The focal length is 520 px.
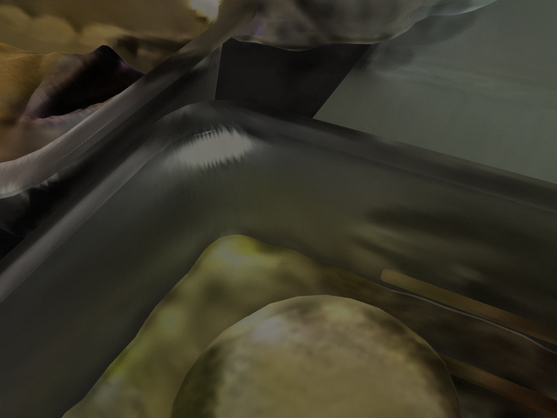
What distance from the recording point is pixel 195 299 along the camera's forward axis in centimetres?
17.4

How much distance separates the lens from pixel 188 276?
0.184 metres

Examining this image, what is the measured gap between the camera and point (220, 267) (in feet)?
0.595

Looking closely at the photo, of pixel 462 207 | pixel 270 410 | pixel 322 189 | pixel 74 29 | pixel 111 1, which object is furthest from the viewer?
pixel 74 29

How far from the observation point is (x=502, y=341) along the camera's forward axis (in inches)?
6.00

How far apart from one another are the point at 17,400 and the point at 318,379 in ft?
0.260

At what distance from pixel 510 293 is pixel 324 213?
5.9cm

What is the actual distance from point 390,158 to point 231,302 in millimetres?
67

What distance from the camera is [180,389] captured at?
0.425 feet

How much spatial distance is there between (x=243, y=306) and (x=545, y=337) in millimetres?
84

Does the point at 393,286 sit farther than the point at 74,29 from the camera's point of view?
No

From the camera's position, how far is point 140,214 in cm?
16.2

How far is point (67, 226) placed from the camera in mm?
145

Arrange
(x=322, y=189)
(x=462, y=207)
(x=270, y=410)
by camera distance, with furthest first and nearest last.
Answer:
(x=322, y=189)
(x=462, y=207)
(x=270, y=410)

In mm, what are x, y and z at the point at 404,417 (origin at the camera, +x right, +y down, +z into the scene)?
(26, 44, 115)

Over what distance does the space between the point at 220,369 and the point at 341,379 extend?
29 mm

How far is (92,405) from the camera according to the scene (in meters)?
0.152

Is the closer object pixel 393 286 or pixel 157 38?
pixel 393 286

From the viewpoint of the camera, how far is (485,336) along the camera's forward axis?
15.4 centimetres

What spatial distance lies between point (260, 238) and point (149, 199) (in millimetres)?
47

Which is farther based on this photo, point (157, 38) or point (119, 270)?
point (157, 38)

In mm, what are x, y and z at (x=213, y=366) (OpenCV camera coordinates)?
(-16, 38, 128)

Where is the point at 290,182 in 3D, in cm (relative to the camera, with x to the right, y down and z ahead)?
(0.4, -0.9, 17.5)
